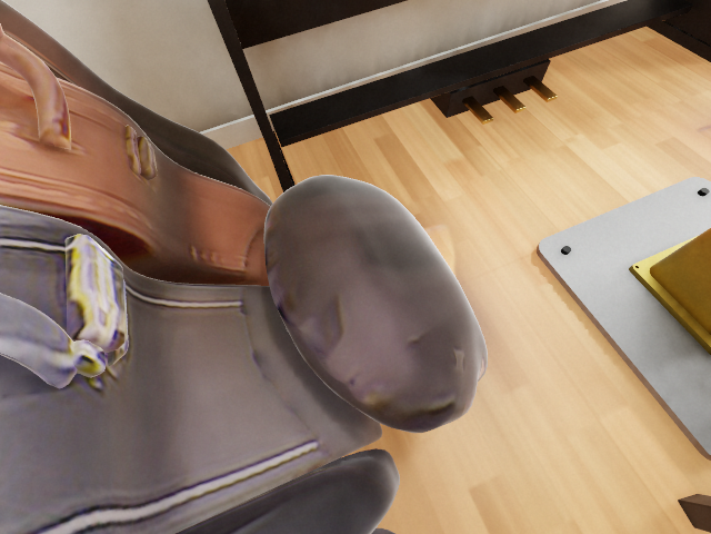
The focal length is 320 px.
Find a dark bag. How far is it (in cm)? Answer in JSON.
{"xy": [370, 289], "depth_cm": 27.0}
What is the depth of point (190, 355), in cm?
24.9
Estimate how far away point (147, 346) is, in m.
0.224
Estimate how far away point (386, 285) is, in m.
0.281
